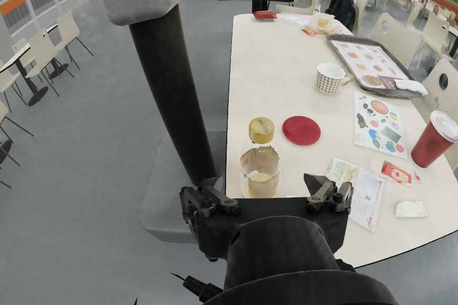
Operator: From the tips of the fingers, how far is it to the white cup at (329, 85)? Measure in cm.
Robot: Approximately 40.8cm.
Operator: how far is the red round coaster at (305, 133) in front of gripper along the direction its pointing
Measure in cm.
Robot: It's 24.0cm.
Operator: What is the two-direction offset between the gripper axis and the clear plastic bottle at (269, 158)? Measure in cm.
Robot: Move the gripper 0.9cm right and 1.4cm up.
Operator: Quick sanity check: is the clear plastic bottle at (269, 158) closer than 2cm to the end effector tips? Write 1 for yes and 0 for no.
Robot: 0
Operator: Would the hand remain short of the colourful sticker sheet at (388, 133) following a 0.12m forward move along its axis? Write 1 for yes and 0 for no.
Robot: 1
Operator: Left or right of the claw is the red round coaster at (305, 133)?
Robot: Confirmed: right.
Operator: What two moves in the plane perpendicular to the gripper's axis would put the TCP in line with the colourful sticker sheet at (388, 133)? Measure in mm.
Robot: You'd move 334mm right and 29mm up.
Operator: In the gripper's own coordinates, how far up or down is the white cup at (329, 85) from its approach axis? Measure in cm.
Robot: It's 14.5cm up.
